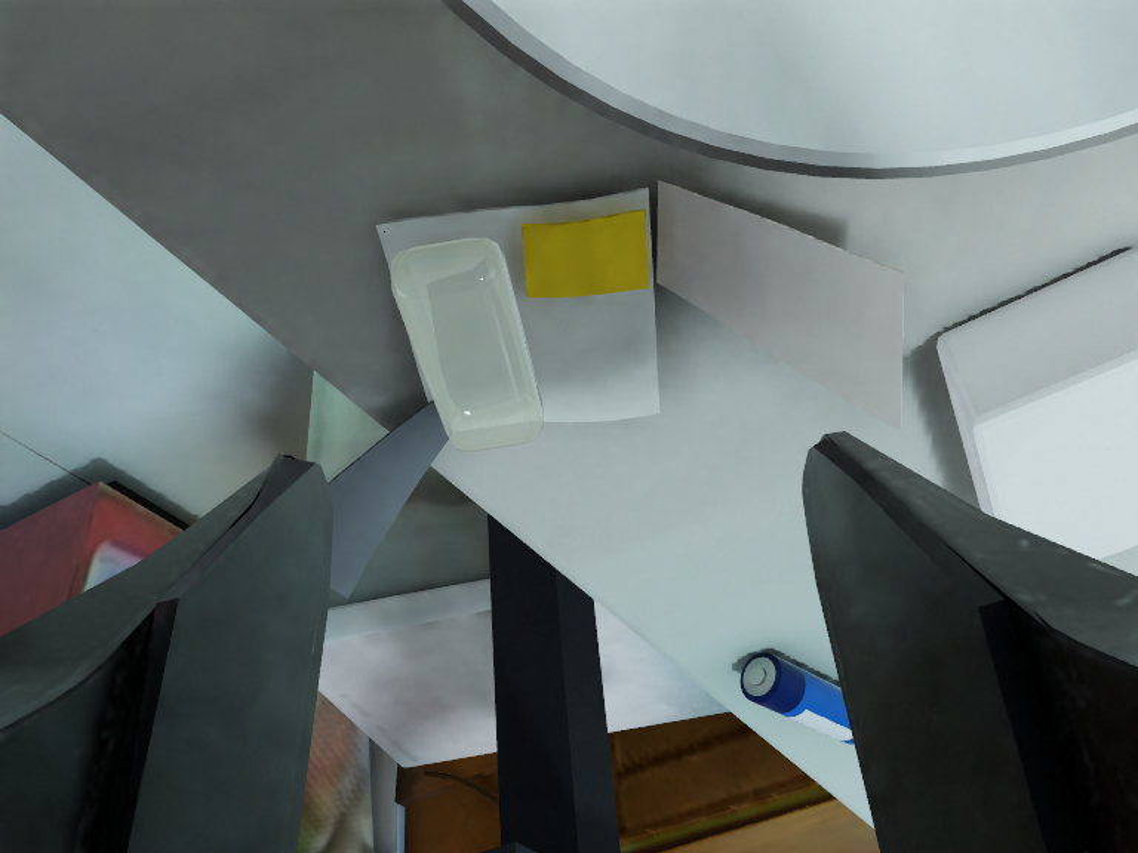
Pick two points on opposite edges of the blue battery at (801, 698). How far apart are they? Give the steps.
Real size ≈ 1.4 cm
Endpoints: (792, 719), (813, 674)
Apparent size = √((813 − 792)² + (719 − 674)²) = 50 px
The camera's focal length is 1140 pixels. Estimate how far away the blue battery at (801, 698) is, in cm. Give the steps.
Depth = focal length × real size ÷ apparent size = 1140 × 1.4 ÷ 50 = 31.9 cm
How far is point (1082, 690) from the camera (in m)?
0.077
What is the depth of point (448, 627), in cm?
72.2
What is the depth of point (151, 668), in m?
0.091
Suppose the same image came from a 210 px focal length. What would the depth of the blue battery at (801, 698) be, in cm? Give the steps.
Depth = focal length × real size ÷ apparent size = 210 × 1.4 ÷ 50 = 5.9 cm
